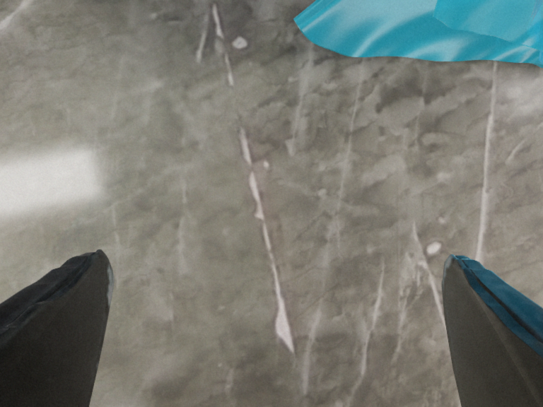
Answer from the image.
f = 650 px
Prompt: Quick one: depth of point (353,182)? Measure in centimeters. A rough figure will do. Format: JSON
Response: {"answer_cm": 33}

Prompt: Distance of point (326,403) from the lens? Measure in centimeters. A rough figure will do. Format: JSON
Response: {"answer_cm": 32}

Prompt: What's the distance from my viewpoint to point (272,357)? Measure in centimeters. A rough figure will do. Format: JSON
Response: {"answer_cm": 31}

